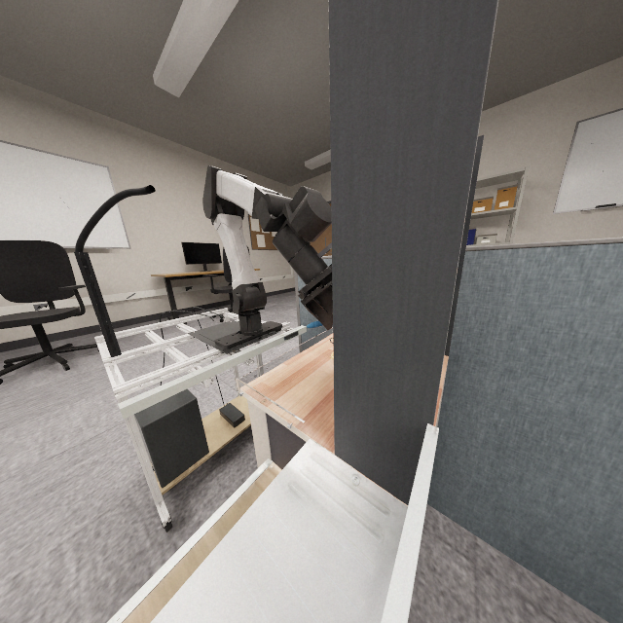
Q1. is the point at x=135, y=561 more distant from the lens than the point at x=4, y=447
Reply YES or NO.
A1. NO.

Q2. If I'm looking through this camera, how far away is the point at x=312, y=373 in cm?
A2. 37.9cm.

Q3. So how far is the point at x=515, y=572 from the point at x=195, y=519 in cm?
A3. 93.9cm.

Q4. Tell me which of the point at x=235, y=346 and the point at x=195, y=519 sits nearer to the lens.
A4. The point at x=235, y=346.

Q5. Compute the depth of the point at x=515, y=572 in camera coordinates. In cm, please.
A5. 49.6cm.

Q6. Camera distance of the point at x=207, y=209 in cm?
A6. 49.9cm.

